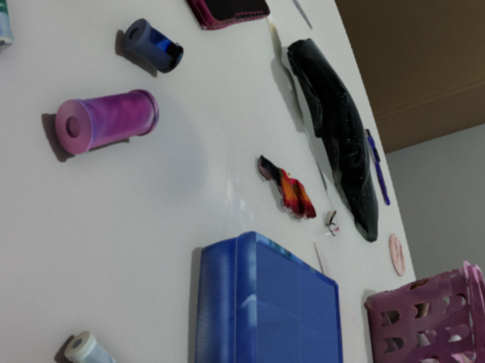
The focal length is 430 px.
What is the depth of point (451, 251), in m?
1.582
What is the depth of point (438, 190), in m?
1.594
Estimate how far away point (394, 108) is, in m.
1.165
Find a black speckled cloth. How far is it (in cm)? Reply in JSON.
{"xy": [348, 143], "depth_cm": 45.1}
